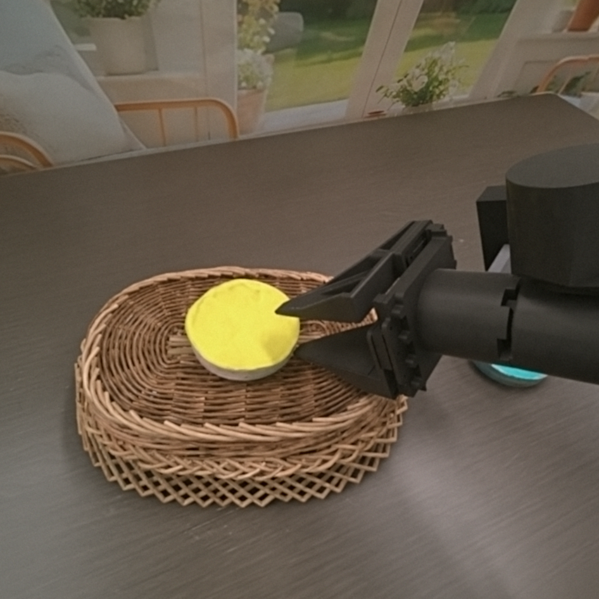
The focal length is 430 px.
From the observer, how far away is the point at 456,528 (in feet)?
1.131

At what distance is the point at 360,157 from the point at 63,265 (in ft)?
1.539

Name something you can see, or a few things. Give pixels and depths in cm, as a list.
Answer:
- tan wicker basket (170,301): 38.6 cm
- round yellow container (236,313): 35.3 cm

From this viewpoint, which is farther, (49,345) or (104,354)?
(49,345)

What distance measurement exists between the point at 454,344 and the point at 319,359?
4.01 inches

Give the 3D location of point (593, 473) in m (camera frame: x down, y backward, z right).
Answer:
(0.156, -0.382, 0.263)

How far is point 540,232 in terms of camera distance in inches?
7.65

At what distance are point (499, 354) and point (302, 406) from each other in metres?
0.152

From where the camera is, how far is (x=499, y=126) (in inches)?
32.04

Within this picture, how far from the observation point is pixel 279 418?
32.3cm

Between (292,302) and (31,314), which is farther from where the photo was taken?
(31,314)

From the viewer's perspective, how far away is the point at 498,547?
0.338 meters

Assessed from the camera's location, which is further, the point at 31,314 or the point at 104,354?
the point at 31,314

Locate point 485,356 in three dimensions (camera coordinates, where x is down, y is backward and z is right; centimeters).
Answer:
(3.4, -25.1, 10.9)

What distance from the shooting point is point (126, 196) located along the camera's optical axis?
23.51 inches

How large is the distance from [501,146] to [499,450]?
22.95 inches

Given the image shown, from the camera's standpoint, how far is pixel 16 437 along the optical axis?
37.0 centimetres

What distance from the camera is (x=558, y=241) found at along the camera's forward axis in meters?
0.190
